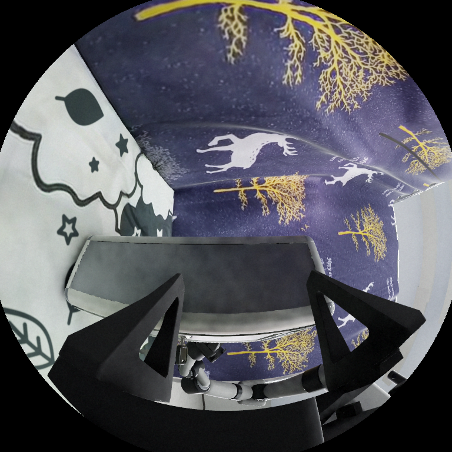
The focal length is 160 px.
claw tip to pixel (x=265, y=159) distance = 0.378 m.
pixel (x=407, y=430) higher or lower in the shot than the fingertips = Lower.
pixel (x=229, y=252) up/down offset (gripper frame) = Down by 0.012 m.
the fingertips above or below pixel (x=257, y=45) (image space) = Below.
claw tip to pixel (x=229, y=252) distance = 0.054 m.
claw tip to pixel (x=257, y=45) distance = 0.236 m.
